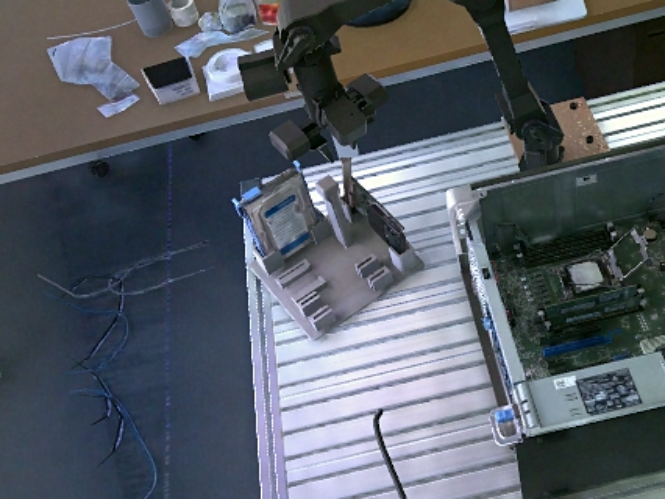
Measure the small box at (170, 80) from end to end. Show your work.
Physical span ≈ 10.0 cm
Edge pixels: (149, 87), (193, 74)
Span in pixels = √((193 - 149)² + (87 - 74)²) = 46 px
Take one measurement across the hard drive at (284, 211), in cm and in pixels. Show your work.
Physical span ≈ 11.1 cm
Edge pixels: (249, 231), (310, 198)
Span in pixels = √((310 - 249)² + (231 - 198)²) = 69 px
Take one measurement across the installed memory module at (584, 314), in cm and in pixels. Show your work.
Physical span ≈ 13.0 cm
Edge pixels: (550, 322), (639, 302)
Span in pixels = √((639 - 550)² + (322 - 302)²) = 91 px
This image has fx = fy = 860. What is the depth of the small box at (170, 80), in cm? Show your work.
Depth = focal length · physical span / span in pixels = 860 · 10.0 / 46 = 187.0 cm
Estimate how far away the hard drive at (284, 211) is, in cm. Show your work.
Depth = focal length · physical span / span in pixels = 860 · 11.1 / 69 = 138.3 cm
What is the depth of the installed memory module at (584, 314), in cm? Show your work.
Depth = focal length · physical span / span in pixels = 860 · 13.0 / 91 = 122.9 cm
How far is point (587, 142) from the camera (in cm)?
148.4
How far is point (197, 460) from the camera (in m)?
2.194
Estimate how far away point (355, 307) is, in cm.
135.3
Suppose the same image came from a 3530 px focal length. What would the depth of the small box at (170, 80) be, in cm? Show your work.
Depth = focal length · physical span / span in pixels = 3530 · 10.0 / 46 = 767.4 cm
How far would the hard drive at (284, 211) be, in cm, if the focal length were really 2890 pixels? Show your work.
Depth = focal length · physical span / span in pixels = 2890 · 11.1 / 69 = 464.9 cm
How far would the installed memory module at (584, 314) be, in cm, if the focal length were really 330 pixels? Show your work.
Depth = focal length · physical span / span in pixels = 330 · 13.0 / 91 = 47.1 cm
